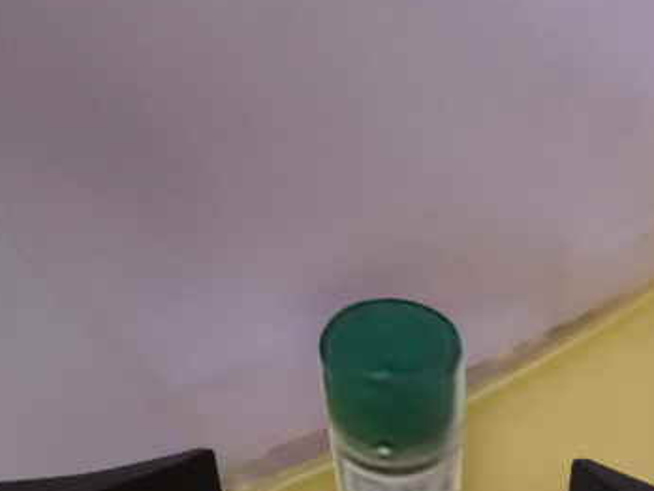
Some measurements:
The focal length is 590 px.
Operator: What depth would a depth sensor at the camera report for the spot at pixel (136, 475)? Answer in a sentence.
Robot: The estimated depth of the spot at pixel (136, 475) from the camera is 81 millimetres.
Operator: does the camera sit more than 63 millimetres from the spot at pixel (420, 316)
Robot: yes
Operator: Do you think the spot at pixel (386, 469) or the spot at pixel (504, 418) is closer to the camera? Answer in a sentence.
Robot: Between the spot at pixel (504, 418) and the spot at pixel (386, 469), the nearer to the camera turns out to be the spot at pixel (386, 469).
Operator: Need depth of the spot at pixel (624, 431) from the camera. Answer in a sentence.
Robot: From the viewpoint of this photo, the spot at pixel (624, 431) is 198 millimetres away.
